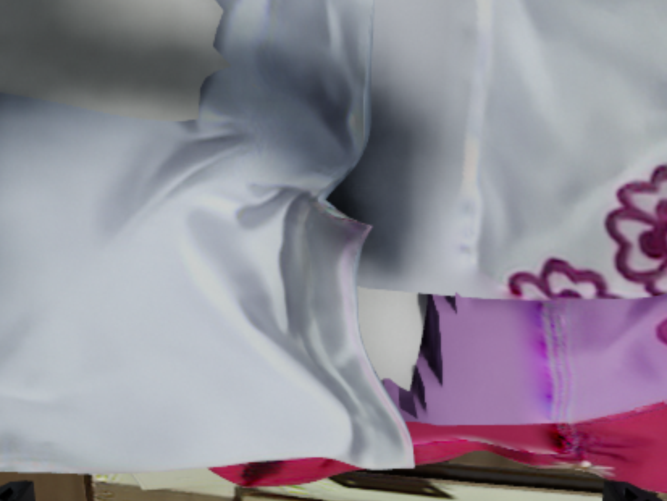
the spot at pixel (117, 440) distance from viewpoint (centimeters) = 26.6
the spot at pixel (112, 369) z distance from camera (centimeters) = 24.8
estimated depth of the spot at pixel (457, 110) (centimeters) = 20.3
far object the spot at pixel (641, 461) vs the spot at pixel (444, 12) = spot at pixel (641, 461)
the spot at pixel (498, 23) observed depth (centimeters) = 18.4
